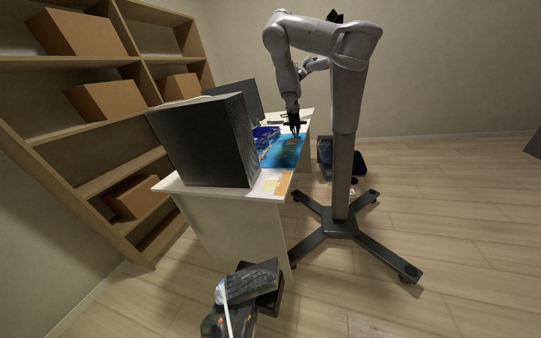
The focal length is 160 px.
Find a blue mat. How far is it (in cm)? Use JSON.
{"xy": [276, 151], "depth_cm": 94.1}
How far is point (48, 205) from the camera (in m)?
1.010
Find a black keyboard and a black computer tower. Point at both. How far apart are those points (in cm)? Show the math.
Black keyboard: pixel (263, 277), depth: about 58.3 cm
Black computer tower: pixel (193, 146), depth: about 63.2 cm
Difference in the image plane: about 56.0 cm
Depth difference = 63.2 - 58.3 = 4.9 cm
Total distance = sqrt(difference in the image plane^2 + depth difference^2) = sqrt(56.0^2 + 4.9^2) = 56.2 cm
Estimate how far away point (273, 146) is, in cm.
102.0
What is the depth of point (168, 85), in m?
1.556
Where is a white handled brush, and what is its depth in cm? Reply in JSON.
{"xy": [221, 294], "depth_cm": 57.8}
